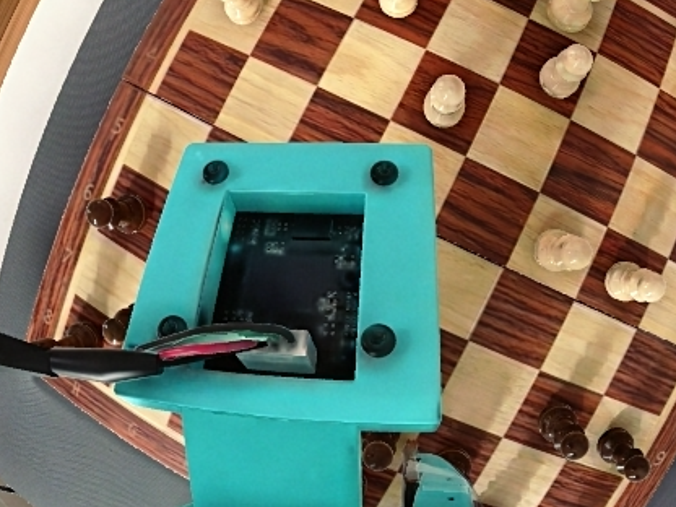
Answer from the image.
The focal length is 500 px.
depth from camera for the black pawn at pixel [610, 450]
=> The black pawn at pixel [610, 450] sits about 16.2 cm away.
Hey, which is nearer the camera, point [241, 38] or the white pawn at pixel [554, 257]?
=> The white pawn at pixel [554, 257] is in front.
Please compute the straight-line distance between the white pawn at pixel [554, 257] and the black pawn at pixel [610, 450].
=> It's about 8.5 cm.
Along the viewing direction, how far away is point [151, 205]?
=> Around 18.8 cm.
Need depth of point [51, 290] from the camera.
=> Roughly 19.8 cm from the viewpoint.
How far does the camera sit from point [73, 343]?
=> Close to 18.1 cm.
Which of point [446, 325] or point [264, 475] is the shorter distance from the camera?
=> Point [264, 475], I think.
